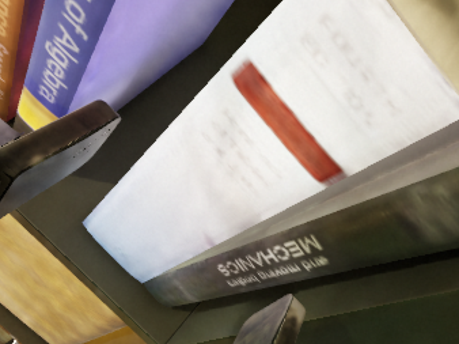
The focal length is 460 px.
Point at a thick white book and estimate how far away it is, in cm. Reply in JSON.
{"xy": [424, 36], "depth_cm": 11.5}
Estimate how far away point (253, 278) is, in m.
0.20
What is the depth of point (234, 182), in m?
0.18
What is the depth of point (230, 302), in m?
0.26
